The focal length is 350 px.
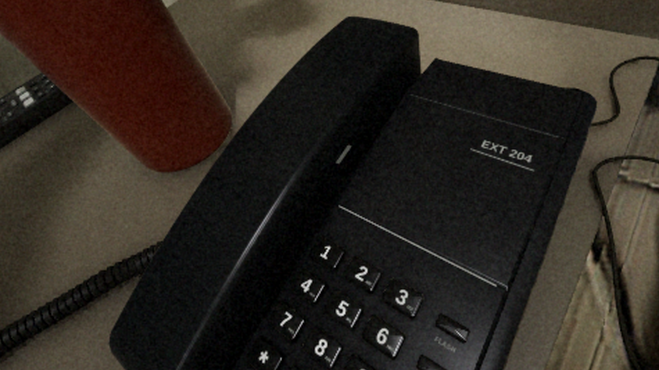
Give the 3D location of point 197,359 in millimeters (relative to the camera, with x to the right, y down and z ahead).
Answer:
(-45, 59, 129)

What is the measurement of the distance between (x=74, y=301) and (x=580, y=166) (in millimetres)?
278

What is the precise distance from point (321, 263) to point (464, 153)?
7.4 centimetres

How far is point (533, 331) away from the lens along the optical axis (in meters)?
0.148

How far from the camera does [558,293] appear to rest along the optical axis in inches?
6.03

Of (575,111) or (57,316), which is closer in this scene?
(575,111)

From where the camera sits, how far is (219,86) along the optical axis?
11.49 inches

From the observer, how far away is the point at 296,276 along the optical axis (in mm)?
140

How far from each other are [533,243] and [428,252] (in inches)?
1.43

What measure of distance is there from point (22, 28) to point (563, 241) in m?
0.263

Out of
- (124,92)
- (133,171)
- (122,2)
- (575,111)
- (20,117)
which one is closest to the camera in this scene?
(575,111)

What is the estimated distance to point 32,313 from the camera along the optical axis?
0.197 metres

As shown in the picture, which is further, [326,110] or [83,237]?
[83,237]

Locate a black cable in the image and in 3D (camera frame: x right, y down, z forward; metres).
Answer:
(597, 186), at (0.134, 0.000, 0.168)

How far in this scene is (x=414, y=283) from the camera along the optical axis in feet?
0.418

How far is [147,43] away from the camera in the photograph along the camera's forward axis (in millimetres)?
180

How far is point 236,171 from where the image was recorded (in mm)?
144

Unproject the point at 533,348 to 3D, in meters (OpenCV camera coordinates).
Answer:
(0.084, 0.066, 0.145)
